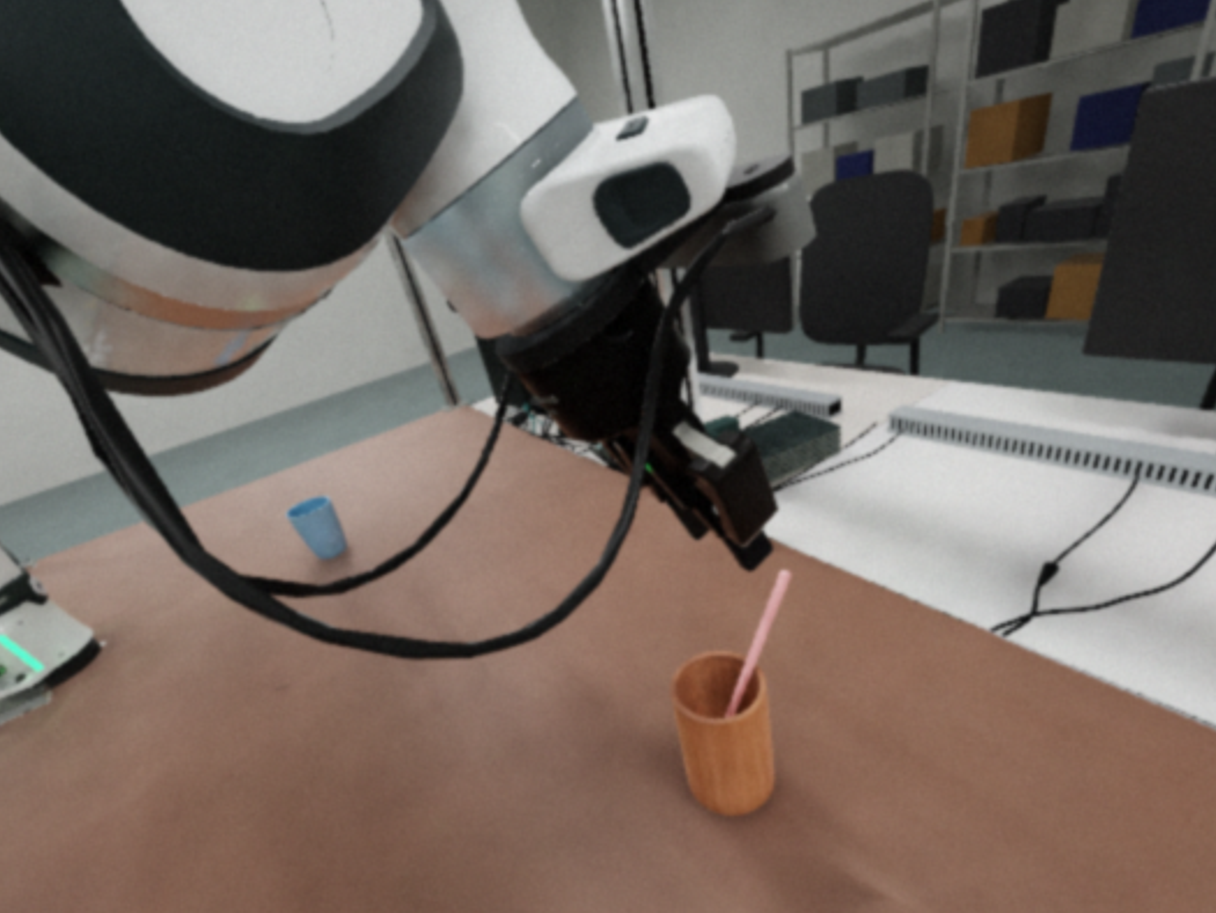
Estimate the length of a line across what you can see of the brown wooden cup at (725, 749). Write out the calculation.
Actual span ≈ 14.6 cm
Opposite edges: (713, 651), (734, 815)
Span in the image = √((734 − 713)² + (815 − 651)²) = 165 px
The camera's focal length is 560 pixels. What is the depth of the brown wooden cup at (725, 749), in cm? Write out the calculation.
Distance from the camera = focal length × actual span ÷ span in the image = 560 × 14.6 ÷ 165 = 49.6 cm
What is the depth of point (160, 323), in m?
0.16
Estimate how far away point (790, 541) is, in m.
0.86
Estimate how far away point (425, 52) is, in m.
0.14
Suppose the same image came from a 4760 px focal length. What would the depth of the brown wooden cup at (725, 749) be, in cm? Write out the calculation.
Distance from the camera = focal length × actual span ÷ span in the image = 4760 × 14.6 ÷ 165 = 421.2 cm
